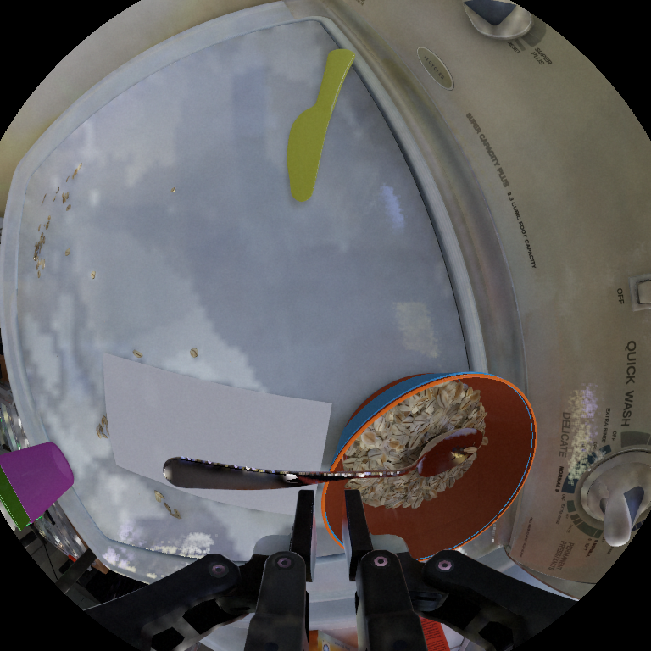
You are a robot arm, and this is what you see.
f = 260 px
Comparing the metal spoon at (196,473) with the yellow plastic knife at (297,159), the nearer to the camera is the metal spoon.
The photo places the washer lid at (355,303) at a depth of fourteen centimetres.
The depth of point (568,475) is nine centimetres.
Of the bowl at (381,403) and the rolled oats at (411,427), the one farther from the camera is the rolled oats.
